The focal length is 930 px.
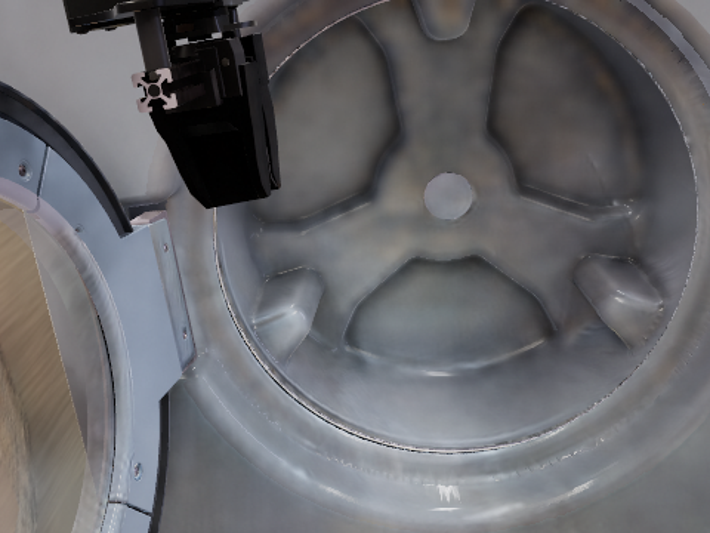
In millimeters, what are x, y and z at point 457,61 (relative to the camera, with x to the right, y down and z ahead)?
(54, -108, 493)

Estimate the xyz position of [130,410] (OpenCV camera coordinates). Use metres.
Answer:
(-0.093, 0.060, 0.385)

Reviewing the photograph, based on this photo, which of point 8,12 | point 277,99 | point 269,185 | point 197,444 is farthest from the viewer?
point 277,99

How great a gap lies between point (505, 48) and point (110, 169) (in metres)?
0.225

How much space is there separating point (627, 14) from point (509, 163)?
12.5 cm

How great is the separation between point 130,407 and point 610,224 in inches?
11.05

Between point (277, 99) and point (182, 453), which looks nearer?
point (182, 453)

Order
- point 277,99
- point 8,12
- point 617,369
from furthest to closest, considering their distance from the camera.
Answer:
point 277,99 → point 617,369 → point 8,12

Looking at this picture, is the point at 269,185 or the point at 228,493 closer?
the point at 269,185

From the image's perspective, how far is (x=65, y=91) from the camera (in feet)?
1.299

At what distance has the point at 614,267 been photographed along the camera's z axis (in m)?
0.510

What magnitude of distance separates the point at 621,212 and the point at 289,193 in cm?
18.6

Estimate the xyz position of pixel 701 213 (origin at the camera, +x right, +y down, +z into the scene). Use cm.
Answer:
(16.0, -2.4, 43.7)

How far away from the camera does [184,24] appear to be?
26.3cm

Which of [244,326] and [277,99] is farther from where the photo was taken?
[277,99]

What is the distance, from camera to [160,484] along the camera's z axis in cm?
41.1

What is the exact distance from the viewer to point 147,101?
235 millimetres

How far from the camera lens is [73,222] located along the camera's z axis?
35.3 centimetres

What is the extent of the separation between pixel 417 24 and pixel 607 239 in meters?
0.157

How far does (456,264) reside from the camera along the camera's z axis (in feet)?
1.780

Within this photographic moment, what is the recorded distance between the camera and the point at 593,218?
520mm

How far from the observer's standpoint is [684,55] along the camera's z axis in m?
0.409

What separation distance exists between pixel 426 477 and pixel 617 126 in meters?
0.217
